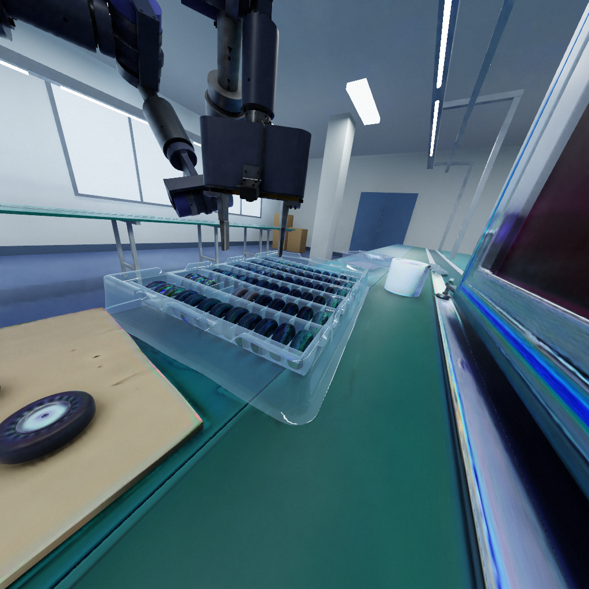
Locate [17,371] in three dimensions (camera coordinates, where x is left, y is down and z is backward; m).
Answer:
(0.244, 0.068, -0.168)

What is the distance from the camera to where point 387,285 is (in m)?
0.56

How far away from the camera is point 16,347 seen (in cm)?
19.3

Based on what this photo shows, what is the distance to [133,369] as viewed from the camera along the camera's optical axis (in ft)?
0.60

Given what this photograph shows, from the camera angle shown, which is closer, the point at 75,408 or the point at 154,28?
the point at 75,408

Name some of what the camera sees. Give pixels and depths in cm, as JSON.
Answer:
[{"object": "white roll", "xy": [405, 276], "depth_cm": 51.7}, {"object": "black wheel", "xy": [42, 424], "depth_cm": 12.0}]

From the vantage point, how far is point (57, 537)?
89mm

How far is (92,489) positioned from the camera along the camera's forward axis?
0.345ft

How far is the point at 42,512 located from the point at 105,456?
26 millimetres

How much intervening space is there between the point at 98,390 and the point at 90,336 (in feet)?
0.32

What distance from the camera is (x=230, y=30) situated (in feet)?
0.82

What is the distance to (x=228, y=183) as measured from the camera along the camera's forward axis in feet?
0.94

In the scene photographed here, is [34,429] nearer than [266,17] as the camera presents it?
Yes

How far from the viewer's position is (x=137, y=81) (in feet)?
1.64

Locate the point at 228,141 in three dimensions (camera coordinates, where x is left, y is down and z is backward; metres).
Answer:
(0.092, -0.213, -0.266)

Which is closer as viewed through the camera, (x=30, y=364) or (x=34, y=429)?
(x=34, y=429)

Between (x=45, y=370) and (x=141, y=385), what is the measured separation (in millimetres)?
90

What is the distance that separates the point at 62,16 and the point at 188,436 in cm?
79.5
